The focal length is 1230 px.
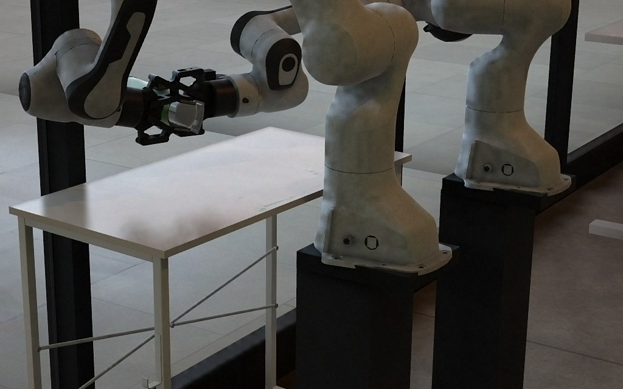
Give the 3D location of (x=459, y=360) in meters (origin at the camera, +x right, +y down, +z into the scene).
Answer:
(0.294, 0.331, 2.452)

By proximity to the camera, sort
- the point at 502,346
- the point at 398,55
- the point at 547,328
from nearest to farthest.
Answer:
the point at 398,55
the point at 502,346
the point at 547,328

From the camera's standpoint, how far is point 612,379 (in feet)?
10.941

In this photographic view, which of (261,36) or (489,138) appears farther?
(261,36)

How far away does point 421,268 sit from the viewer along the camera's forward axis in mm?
1875

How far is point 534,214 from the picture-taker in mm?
2433

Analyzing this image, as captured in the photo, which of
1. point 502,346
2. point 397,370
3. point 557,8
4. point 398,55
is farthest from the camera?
point 502,346

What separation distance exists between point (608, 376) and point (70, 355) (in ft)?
4.995

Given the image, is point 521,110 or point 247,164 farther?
point 247,164

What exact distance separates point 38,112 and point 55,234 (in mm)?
446

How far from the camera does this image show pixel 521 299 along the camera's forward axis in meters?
2.455

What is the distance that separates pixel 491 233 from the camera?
7.681ft

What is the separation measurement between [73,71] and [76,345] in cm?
73.2

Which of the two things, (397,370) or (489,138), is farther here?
(489,138)

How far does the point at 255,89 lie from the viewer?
2.513 m

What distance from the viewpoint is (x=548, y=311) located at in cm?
378.6

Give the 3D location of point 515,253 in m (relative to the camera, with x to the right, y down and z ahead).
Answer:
(0.394, 0.114, 2.382)

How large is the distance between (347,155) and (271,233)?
43.71 inches

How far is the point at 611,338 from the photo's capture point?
3.594 m

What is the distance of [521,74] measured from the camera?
2.292 meters

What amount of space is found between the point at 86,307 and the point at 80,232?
411 millimetres

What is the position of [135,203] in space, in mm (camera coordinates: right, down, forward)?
(-337, 18, 2355)

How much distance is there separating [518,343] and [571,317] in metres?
1.316
